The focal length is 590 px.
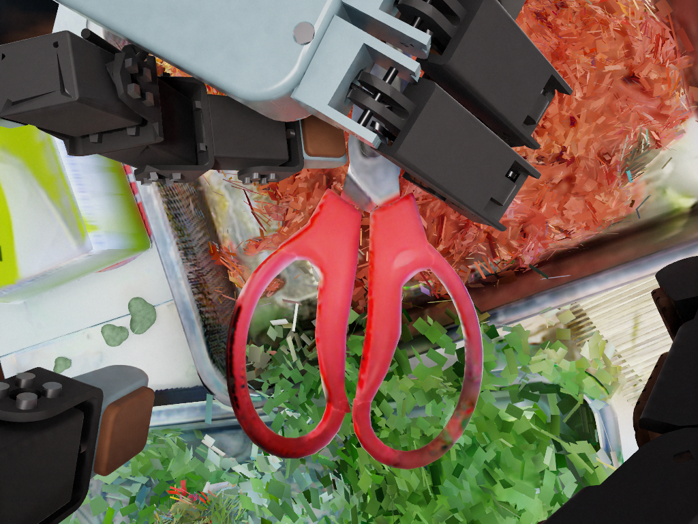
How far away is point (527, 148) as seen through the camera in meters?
0.351

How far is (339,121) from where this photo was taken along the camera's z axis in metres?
0.140

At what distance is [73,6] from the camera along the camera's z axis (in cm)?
15.0

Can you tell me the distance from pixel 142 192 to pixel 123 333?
9.9cm

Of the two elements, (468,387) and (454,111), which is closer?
(454,111)

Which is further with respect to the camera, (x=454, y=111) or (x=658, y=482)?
(x=454, y=111)

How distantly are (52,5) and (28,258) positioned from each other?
0.201 m

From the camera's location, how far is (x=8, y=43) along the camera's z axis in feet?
0.482

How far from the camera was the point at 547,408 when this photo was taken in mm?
354

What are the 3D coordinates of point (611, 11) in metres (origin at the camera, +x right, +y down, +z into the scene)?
(0.160, -0.152, 0.360)

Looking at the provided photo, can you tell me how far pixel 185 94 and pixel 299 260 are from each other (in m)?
0.169

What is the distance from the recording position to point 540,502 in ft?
1.151

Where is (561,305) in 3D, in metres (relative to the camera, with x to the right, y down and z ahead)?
(0.113, 0.023, 0.314)

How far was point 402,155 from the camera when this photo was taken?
0.147 meters

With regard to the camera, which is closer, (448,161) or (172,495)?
(448,161)

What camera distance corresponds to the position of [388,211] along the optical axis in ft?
0.776

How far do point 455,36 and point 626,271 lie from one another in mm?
216
